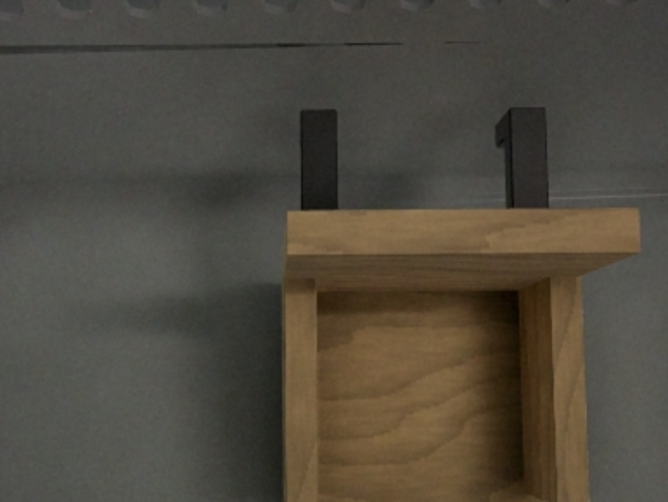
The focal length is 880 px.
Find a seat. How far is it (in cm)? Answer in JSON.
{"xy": [468, 412], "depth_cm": 15.2}
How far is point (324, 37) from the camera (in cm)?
15.0
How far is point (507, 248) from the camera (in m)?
0.115
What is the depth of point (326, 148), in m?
0.144
